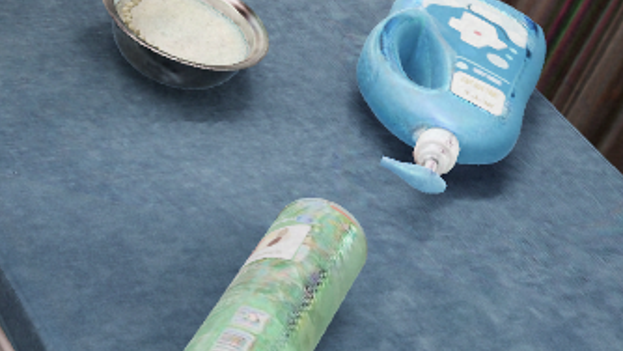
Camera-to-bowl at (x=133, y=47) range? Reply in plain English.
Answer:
The bowl at (x=133, y=47) lies at roughly 1132 mm from the camera.
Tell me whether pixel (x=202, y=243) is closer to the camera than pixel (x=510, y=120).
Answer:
Yes
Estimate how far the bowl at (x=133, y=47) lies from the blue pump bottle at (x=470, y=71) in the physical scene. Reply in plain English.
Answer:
A straight line from the blue pump bottle at (x=470, y=71) to the bowl at (x=133, y=47) would be 277 mm long.
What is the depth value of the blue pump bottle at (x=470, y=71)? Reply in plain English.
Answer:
The depth at the blue pump bottle at (x=470, y=71) is 1221 mm.
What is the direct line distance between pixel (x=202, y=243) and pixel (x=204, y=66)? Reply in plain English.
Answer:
Measured point to point, pixel (x=202, y=243) and pixel (x=204, y=66) are 156 mm apart.
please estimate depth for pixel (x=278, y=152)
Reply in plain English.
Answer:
Pixel (x=278, y=152) sits 1144 mm from the camera.
